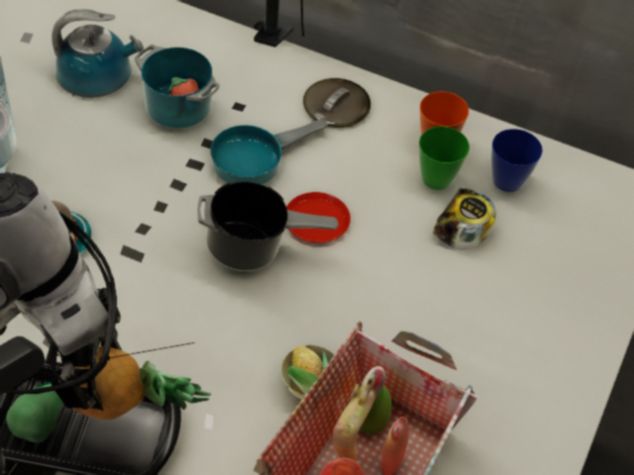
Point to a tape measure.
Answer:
(464, 232)

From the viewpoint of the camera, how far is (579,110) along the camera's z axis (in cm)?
223.2

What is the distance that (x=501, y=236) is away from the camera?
1780 millimetres

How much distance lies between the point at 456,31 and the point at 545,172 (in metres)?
0.471

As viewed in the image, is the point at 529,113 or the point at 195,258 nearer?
the point at 195,258

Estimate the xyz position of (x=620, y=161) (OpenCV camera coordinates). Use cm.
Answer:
(59.8, -14.9, 229.4)

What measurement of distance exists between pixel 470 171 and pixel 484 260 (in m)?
0.179

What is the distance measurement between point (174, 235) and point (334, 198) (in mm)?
252

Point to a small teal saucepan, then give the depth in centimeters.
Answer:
(256, 150), 185.7 centimeters

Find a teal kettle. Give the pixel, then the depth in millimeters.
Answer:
(98,82), 1894 millimeters

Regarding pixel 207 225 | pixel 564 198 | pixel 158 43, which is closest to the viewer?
pixel 207 225

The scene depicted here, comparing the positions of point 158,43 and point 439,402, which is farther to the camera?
point 158,43

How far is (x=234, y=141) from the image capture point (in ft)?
6.125

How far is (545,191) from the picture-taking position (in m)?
1.842

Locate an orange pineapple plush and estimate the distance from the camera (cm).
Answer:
(117, 387), 138.8 cm

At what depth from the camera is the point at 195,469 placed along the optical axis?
1506mm

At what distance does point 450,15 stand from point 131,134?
69.3 centimetres

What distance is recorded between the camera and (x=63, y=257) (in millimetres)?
1222

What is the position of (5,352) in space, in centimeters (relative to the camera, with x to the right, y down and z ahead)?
(-30.1, 11.1, 112.5)

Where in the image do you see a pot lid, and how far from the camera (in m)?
[349, 98], 1.933 m

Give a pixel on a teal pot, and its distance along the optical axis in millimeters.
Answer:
(168, 61), 1901 millimeters

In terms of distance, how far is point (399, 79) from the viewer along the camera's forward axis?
2.379 meters

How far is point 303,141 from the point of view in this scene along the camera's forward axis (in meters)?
1.881
